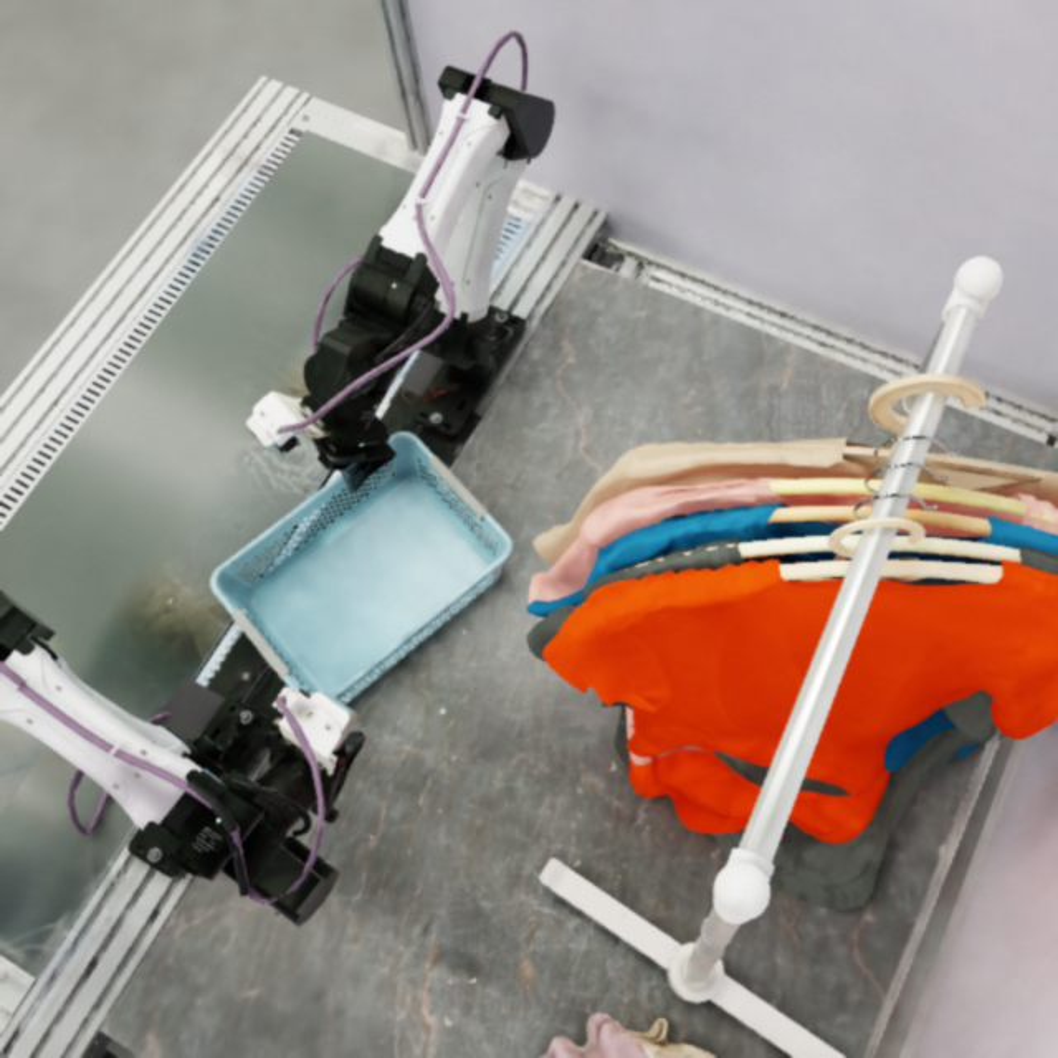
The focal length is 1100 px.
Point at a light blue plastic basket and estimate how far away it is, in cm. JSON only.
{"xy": [405, 557], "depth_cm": 136.5}
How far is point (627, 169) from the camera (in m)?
1.458
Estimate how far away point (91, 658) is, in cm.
133.7
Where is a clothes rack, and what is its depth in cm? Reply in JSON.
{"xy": [708, 977], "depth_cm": 111.7}
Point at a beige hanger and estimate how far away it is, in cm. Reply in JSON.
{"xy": [876, 410], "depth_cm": 82.6}
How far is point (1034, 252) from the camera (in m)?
1.229
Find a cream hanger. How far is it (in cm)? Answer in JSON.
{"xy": [999, 552], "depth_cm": 84.1}
